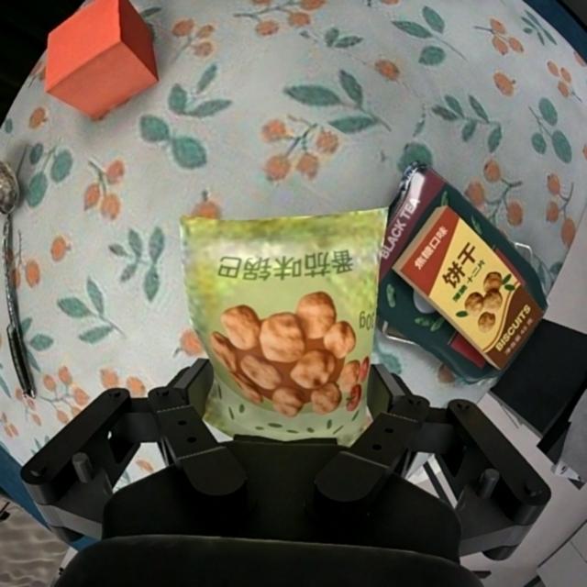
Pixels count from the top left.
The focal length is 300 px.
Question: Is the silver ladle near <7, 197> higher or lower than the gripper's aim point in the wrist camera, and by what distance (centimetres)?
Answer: 13.4 cm up

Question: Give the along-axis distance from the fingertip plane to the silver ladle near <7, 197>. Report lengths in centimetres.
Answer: 7.3 cm

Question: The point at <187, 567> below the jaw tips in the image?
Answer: Yes

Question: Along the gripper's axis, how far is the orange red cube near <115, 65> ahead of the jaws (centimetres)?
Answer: 2.7 cm

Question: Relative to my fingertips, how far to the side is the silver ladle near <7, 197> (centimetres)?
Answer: 30.3 cm to the left

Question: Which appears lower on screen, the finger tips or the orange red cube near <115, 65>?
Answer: The finger tips

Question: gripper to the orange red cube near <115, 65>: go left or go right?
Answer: Left

